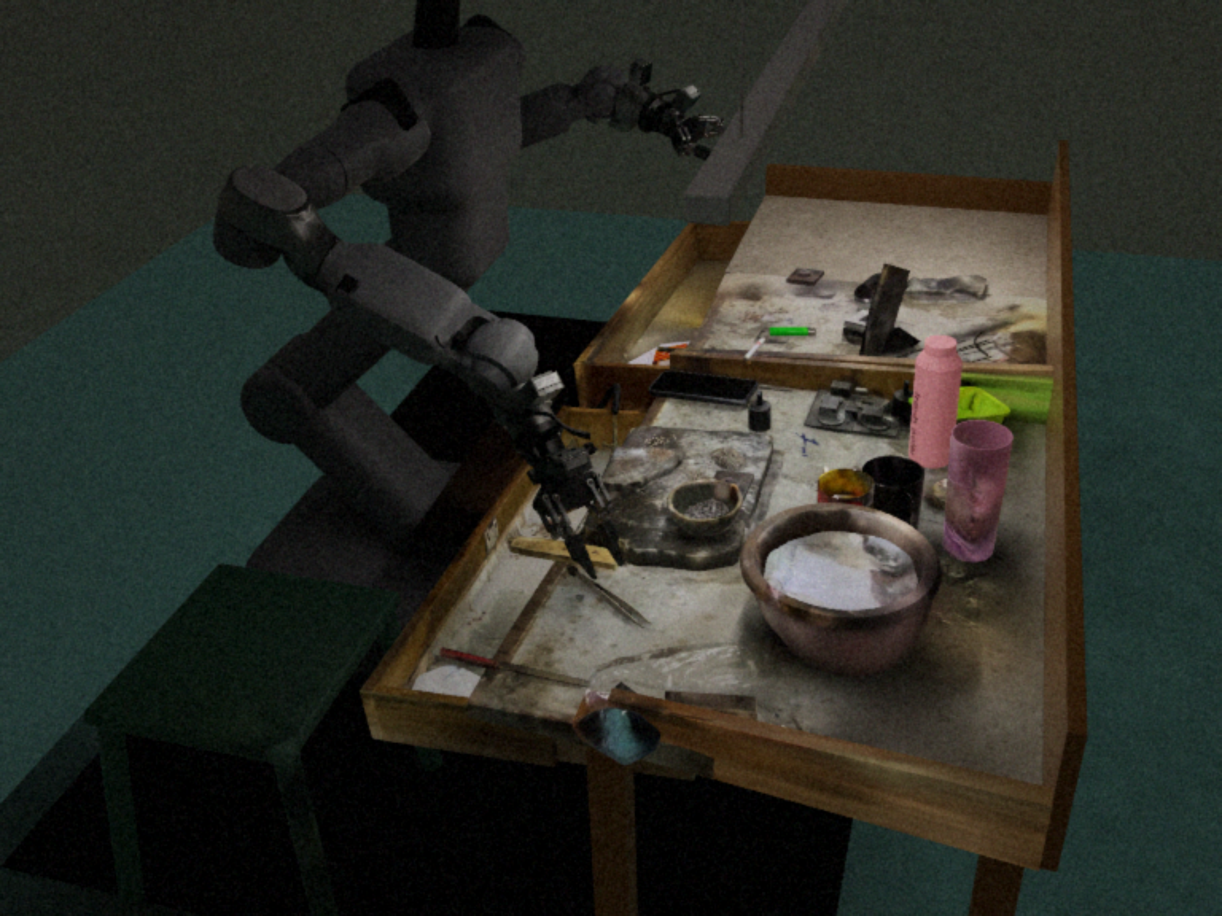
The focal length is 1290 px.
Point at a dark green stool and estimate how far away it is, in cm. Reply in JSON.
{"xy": [284, 659], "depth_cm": 203.5}
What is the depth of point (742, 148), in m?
1.296
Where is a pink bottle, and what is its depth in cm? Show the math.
Location: (934, 415)
Edges: (911, 408), (957, 412)
Size in the image = sqrt((957 - 911)^2 + (412 - 408)^2) = 46 px
True size: about 6.3 cm
Distance from the camera = focal length * true size / size in the image = 1290 * 6.3 / 46 = 176.7 cm
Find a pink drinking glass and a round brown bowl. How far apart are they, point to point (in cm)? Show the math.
Pink drinking glass: at (974, 508), depth: about 161.5 cm
Round brown bowl: at (877, 608), depth: about 141.3 cm
Gap across the image: about 19.3 cm
Depth gap = 161.5 - 141.3 = 20.2 cm
Straight-line distance = sqrt(gap across the image^2 + depth gap^2) = sqrt(19.3^2 + 20.2^2) = 27.9 cm
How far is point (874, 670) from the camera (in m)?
1.471
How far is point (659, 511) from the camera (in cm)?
173.3
